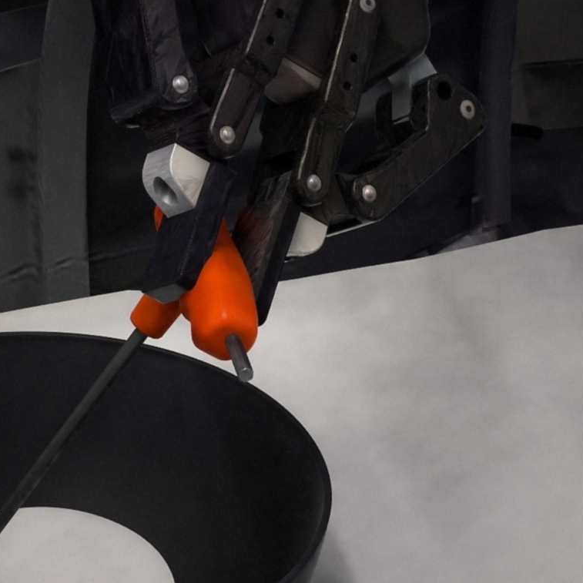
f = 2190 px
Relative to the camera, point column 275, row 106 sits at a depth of 0.643 m.
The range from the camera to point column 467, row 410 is 0.762 m.
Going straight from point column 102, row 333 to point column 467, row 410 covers 0.131 m.
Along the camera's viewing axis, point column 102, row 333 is 0.776 m out.
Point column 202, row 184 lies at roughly 0.601 m from the camera.
